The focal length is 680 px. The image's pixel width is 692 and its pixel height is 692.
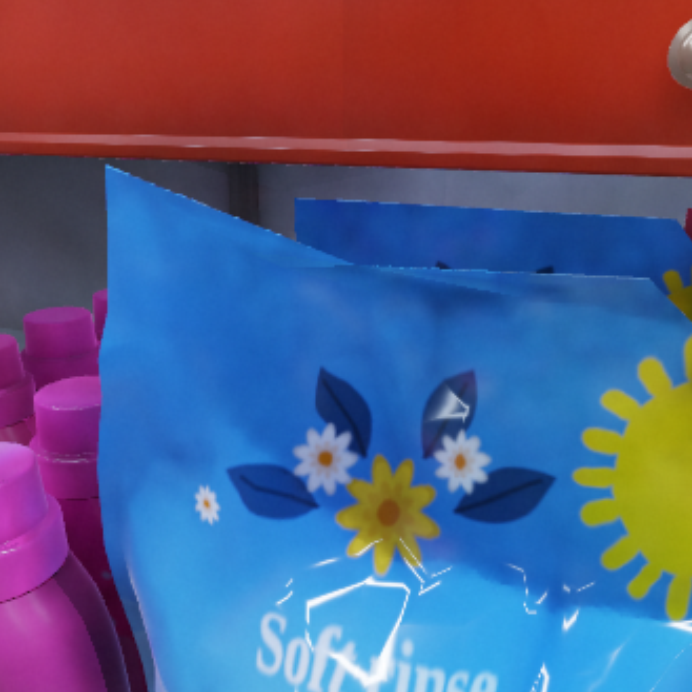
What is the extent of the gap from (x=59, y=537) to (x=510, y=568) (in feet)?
0.551

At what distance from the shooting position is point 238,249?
156 mm

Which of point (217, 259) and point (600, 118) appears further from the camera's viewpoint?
point (217, 259)

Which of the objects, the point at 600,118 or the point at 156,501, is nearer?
the point at 600,118

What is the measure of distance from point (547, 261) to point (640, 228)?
3.8 cm

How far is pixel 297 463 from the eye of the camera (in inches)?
6.77

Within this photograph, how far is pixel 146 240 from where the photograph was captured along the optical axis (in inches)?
6.19

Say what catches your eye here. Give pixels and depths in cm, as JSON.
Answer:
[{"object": "blue refill pouch", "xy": [615, 562], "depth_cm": 15.3}]

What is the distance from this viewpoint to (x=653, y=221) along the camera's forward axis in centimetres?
26.8

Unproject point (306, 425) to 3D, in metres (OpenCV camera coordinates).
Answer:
(-0.010, 0.021, 0.171)

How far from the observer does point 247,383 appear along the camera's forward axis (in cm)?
16.9

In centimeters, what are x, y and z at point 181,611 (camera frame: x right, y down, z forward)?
(-4.4, 7.2, 18.0)

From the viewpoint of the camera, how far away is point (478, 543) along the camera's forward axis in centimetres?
16.3

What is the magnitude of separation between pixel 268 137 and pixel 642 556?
0.123 meters

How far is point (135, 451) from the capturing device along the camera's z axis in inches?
7.26

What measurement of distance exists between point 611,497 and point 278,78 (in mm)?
116

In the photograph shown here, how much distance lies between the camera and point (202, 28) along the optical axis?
0.136 m
